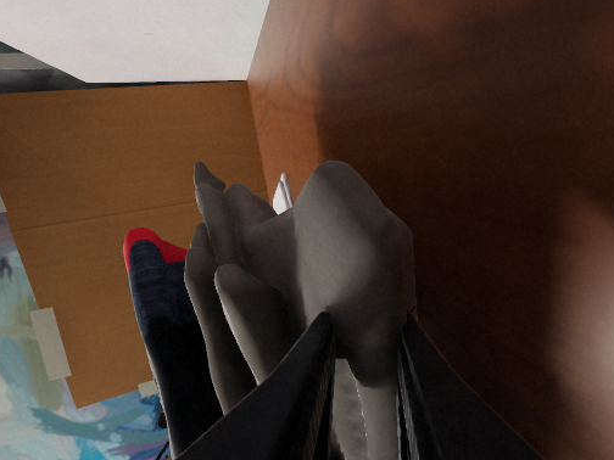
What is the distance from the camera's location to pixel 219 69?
0.791 m

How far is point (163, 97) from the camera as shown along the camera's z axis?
2.945ft

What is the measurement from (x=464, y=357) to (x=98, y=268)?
1.022 m

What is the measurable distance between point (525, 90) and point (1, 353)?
125.9 centimetres

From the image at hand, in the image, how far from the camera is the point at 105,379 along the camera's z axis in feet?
3.459

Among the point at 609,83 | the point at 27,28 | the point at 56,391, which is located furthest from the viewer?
the point at 56,391

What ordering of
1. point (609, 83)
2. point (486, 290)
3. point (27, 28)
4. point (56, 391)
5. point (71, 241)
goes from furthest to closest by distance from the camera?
point (56, 391)
point (71, 241)
point (27, 28)
point (486, 290)
point (609, 83)

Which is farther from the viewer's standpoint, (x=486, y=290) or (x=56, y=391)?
(x=56, y=391)

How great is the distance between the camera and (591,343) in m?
0.085

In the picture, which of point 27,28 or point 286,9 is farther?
point 27,28

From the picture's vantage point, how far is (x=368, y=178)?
0.227 metres

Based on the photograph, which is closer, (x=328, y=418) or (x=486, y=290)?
(x=328, y=418)

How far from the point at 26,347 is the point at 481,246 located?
47.14 inches

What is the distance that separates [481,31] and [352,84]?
12.8 cm

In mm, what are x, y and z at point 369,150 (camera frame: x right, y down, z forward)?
(47, -57, 215)

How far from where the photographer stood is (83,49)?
606mm

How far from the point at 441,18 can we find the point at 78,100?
987 mm

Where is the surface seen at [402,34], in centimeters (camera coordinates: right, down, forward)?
(5.0, -9.9, 14.6)

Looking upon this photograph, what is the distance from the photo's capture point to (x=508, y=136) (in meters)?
0.098

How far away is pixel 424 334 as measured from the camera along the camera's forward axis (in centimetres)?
7.3

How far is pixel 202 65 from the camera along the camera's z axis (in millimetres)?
740

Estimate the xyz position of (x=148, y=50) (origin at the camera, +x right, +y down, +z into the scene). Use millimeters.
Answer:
(-272, -330, 623)

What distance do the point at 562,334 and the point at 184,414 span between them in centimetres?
15.2
